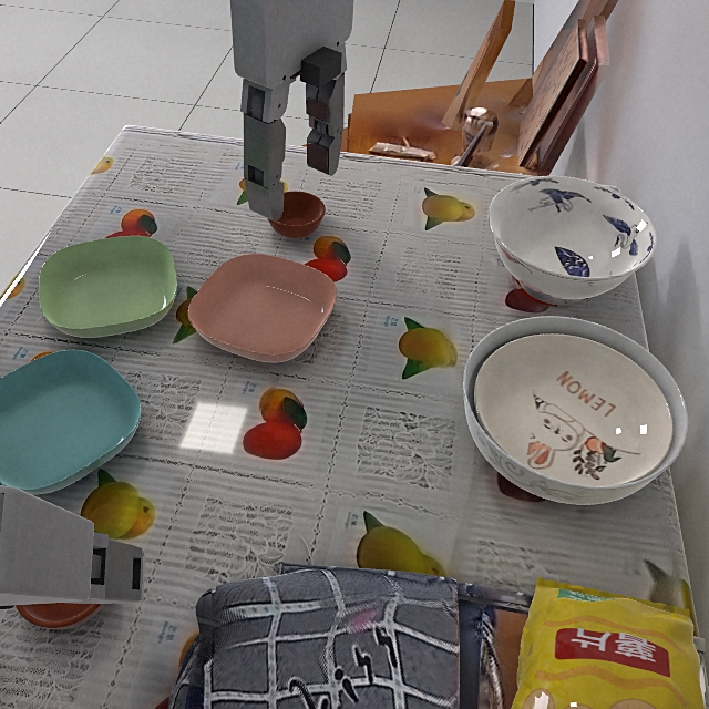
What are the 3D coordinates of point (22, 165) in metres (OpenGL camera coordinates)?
(-1.032, 0.587, -2.273)

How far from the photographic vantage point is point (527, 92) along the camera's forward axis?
1.577m

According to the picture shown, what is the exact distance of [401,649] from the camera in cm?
52.9

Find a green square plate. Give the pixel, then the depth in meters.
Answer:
(125, 302), 0.818 meters

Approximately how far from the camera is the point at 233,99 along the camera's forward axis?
2.596 meters

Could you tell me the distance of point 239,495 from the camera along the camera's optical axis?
2.166 feet

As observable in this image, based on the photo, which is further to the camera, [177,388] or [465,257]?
[465,257]

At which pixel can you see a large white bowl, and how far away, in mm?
(514, 329), 726 mm

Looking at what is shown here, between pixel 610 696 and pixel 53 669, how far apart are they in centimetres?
39.9

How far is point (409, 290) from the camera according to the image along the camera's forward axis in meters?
0.854

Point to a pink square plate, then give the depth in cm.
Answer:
[287,321], 80.7 cm

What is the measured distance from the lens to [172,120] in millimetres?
2486

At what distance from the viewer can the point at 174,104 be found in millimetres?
2555

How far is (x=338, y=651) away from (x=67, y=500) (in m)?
0.286

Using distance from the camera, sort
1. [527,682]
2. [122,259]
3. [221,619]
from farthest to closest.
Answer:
1. [122,259]
2. [221,619]
3. [527,682]

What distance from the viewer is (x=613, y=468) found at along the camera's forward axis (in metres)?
0.671

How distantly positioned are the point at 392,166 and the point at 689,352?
0.477 meters

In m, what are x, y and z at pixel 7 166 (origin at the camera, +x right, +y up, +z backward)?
(-1.077, 0.582, -2.266)

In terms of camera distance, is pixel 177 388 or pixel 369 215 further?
pixel 369 215

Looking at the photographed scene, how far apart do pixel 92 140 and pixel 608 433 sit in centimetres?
215.3
